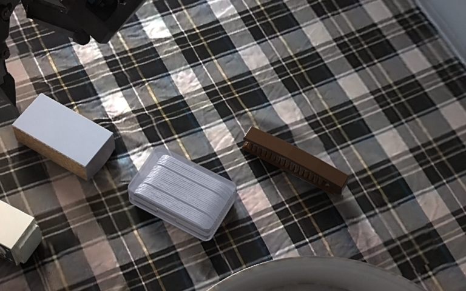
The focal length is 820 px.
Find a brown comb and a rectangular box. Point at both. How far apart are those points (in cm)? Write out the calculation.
Brown comb: at (307, 168), depth ≈ 68.1 cm
Rectangular box: at (47, 131), depth ≈ 68.4 cm
Offset across the image ≈ 22.0 cm
Depth offset = 68.4 - 68.1 = 0.3 cm
Distance = √(offset across the image² + depth offset²) = √(22.0² + 0.3²) = 22.0 cm
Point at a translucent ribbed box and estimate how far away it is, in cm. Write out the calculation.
Location: (190, 188)
Edges: (138, 170), (225, 215)
Size in the image = √((225 - 138)² + (215 - 170)²) = 98 px
True size ≈ 8.1 cm
Distance = focal length × true size / size in the image = 820 × 8.1 / 98 = 67.8 cm
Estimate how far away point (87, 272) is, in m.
0.646
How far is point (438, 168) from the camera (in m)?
0.719
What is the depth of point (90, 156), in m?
0.674
